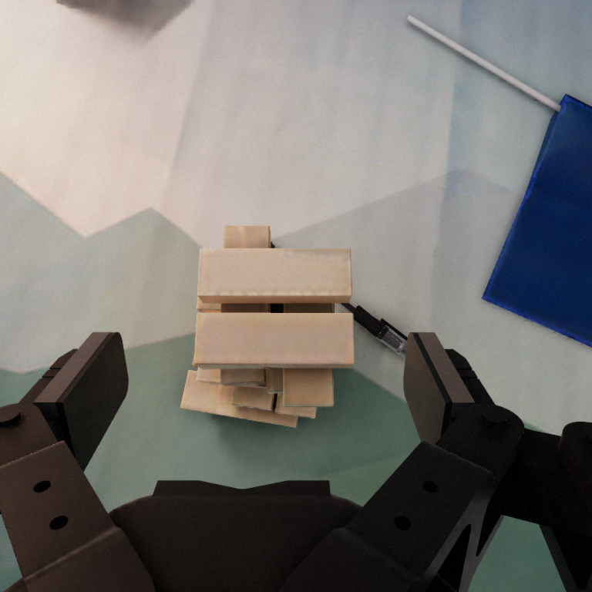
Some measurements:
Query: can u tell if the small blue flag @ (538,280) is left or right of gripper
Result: Right, as far as I can tell.
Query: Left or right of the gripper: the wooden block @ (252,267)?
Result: Left.
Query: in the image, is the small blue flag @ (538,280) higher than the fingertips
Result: Yes.
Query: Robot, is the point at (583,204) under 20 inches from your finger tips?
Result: Yes
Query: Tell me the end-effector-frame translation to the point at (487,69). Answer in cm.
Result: In the end effector's own frame, reaching the point at (487,69) takes a move of 17 centimetres right, 9 centimetres up and 32 centimetres forward.
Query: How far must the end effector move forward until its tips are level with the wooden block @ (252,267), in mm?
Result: About 88 millimetres along the axis.
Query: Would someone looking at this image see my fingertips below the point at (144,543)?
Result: No.
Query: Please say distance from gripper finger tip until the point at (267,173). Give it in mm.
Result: 256 millimetres, roughly.
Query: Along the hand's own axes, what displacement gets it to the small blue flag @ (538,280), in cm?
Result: The gripper should go 19 centimetres right, 5 centimetres down and 20 centimetres forward.
